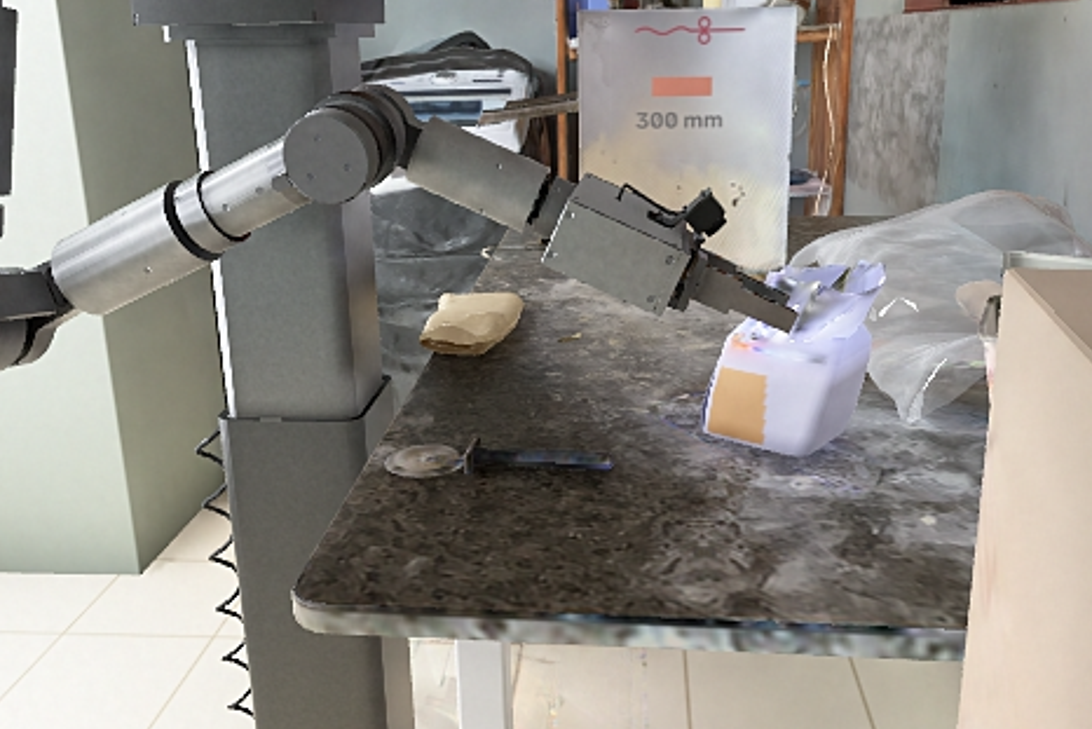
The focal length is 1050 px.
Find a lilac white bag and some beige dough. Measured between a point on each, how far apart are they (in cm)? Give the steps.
Lilac white bag: at (826, 359), depth ≈ 87.8 cm
Beige dough: at (458, 322), depth ≈ 125.3 cm
Gap in the image plane ≈ 35.0 cm
Depth gap = 125.3 − 87.8 = 37.5 cm
Straight-line distance = √(gap in the image plane² + depth gap²) = √(35.0² + 37.5²) = 51.3 cm
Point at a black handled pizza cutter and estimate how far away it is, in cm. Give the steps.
Position in the image: (472, 458)
Edges: (386, 460), (588, 450)
Span in the image = √((588 − 386)² + (460 − 450)²) = 202 px
Real span ≈ 17.7 cm
Distance = focal length × real span / span in the image = 1050 × 17.7 / 202 = 92.0 cm
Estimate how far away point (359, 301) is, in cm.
113.4
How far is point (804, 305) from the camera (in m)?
0.874
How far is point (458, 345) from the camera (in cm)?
118.5
